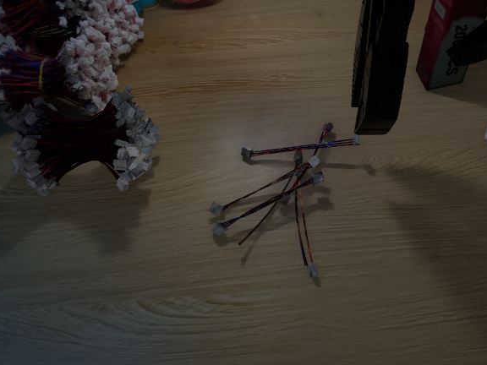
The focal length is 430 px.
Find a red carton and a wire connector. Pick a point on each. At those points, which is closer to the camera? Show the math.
Red carton: pixel (439, 73), depth ≈ 45.5 cm
Wire connector: pixel (357, 138), depth ≈ 39.6 cm
Comparison: 39.6 < 45.5
Closer to the camera: wire connector
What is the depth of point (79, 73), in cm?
43.1
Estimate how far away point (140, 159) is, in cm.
37.5
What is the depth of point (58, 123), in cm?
40.0
